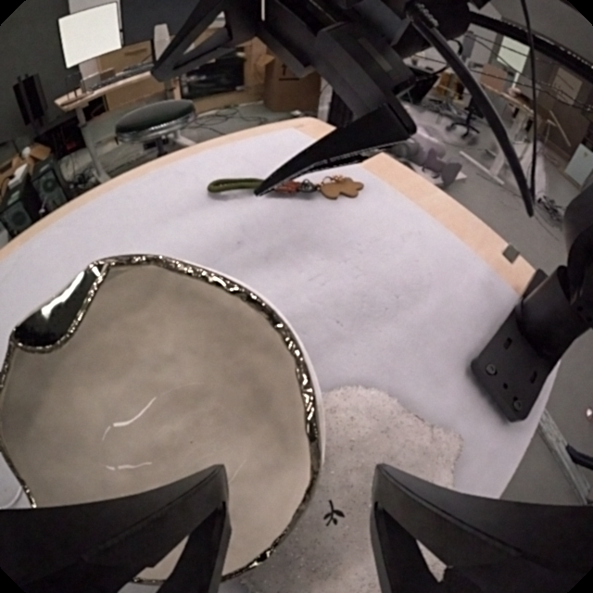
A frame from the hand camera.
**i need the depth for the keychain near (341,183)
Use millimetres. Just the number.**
301

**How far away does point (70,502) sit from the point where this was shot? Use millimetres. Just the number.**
71

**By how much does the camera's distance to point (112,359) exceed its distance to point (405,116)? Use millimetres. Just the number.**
27

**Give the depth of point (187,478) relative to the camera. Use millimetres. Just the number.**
52

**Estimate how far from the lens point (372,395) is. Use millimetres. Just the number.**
153

